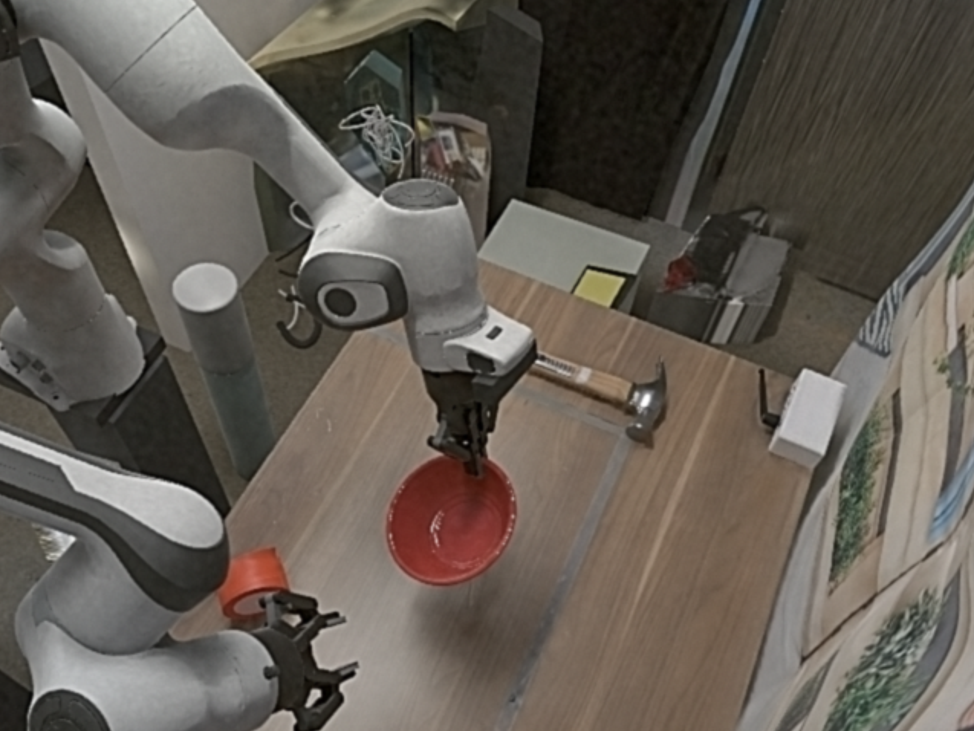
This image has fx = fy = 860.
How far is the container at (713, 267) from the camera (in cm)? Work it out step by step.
Physical span ≈ 28.3 cm
Edge pixels: (680, 254), (776, 291)
Apparent span = √((776 - 680)² + (291 - 254)²) = 103 px
Depth = focal length · physical span / apparent span = 860 · 28.3 / 103 = 236.3 cm
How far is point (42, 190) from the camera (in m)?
1.004
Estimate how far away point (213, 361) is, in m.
1.786
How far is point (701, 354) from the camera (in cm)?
138.3
